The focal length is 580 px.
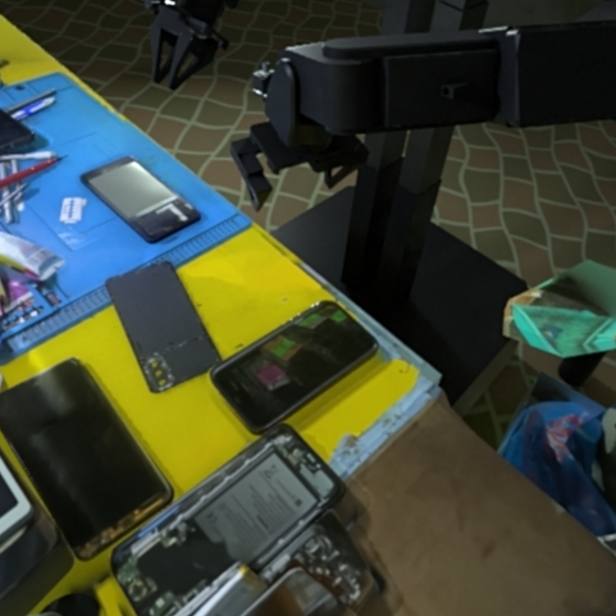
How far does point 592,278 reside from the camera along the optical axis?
4.431 feet

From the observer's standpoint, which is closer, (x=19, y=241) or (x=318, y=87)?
(x=318, y=87)

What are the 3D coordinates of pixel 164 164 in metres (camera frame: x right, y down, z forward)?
(-0.194, -0.203, 0.800)

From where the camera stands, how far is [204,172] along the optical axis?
196.3cm

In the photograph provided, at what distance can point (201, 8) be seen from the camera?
77.9 cm

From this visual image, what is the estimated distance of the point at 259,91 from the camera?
0.641 metres

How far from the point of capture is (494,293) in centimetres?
135.9

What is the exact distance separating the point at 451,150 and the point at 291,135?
1759mm

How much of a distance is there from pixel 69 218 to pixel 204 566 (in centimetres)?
43.9

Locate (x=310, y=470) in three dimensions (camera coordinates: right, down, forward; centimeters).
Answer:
(0.6, 13.4, 52.6)

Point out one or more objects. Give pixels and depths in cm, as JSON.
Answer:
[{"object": "green container", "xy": [570, 310], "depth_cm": 128.2}, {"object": "disassembled phone", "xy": [267, 489], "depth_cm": 51.5}, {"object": "black back cover", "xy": [156, 301], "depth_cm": 64.8}]

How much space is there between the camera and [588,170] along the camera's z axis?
212.5cm

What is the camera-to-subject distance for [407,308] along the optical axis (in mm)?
1317

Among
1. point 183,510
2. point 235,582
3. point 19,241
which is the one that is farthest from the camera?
point 19,241

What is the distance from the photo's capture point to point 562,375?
150.0 cm

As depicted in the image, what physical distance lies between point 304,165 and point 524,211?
797mm

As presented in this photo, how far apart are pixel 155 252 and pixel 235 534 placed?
33.7cm
